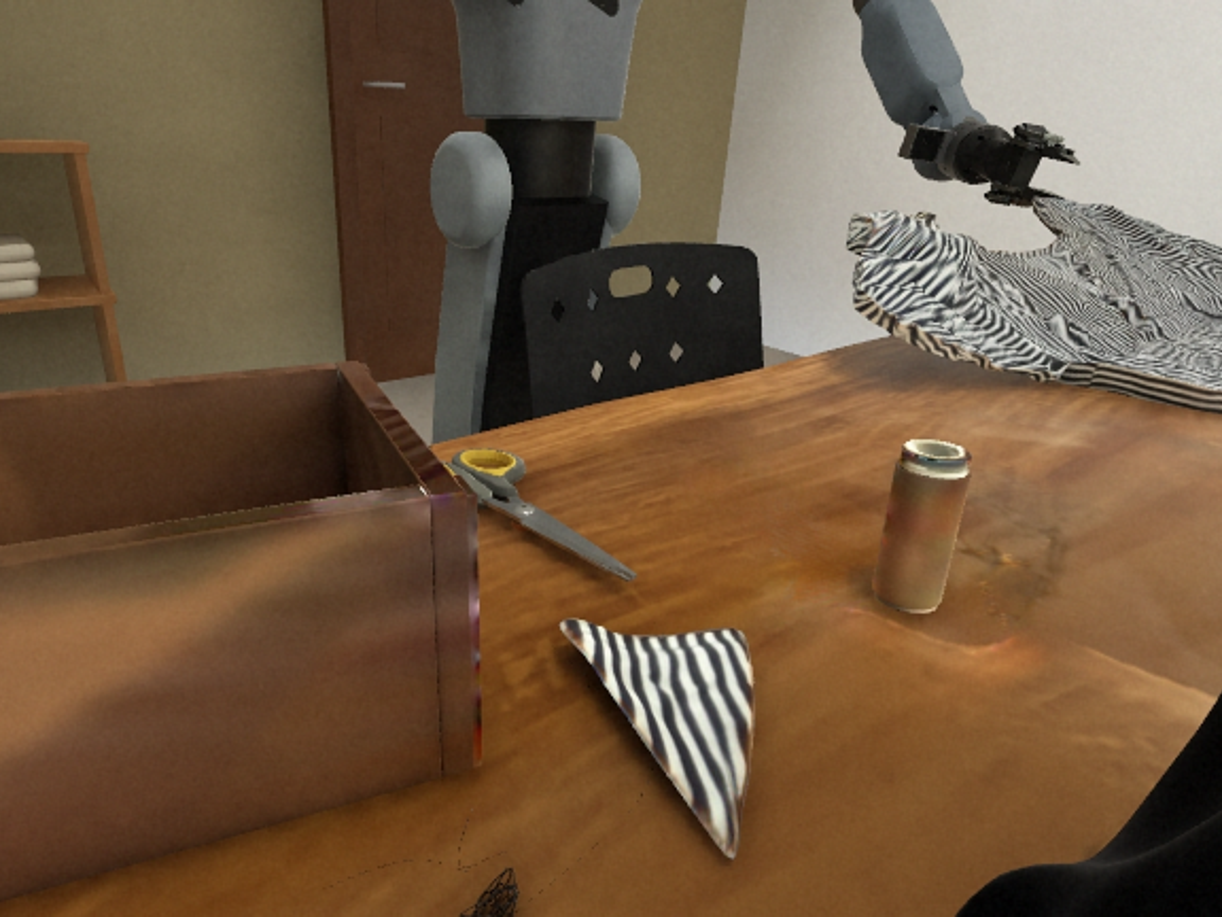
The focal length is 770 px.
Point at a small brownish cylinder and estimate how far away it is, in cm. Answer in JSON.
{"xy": [915, 569], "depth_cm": 26.5}
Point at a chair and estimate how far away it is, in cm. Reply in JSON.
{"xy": [563, 385], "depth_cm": 93.9}
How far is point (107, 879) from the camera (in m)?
0.172
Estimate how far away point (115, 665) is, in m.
0.157
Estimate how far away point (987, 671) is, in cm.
24.4
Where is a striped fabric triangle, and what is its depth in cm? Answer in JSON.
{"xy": [701, 671], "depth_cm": 23.8}
